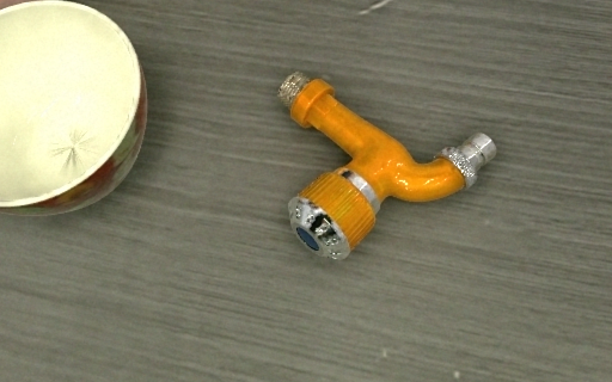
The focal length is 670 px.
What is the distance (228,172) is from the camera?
1.214ft

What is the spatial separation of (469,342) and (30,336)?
0.732ft

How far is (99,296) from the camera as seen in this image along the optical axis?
0.350 meters

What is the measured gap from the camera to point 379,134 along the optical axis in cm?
34.7

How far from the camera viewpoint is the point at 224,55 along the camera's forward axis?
39.8 centimetres

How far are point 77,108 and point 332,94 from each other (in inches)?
5.94

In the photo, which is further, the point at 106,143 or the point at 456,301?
the point at 106,143

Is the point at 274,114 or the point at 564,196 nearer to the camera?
the point at 564,196

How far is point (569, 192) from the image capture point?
1.159 feet

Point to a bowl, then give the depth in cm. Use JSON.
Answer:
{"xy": [25, 90], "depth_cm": 37.7}

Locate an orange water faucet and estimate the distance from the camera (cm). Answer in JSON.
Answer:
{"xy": [332, 229], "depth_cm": 31.4}

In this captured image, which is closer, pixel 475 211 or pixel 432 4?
pixel 475 211

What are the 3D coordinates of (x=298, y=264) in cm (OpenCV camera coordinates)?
(-0.4, 3.8, 34.9)

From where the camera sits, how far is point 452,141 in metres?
0.368

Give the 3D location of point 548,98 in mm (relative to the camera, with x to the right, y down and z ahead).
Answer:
(134, -51, 373)

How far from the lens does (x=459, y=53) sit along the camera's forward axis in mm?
387

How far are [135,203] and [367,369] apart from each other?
0.501 ft

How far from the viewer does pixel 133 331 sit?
342 mm

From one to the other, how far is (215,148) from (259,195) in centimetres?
3.9
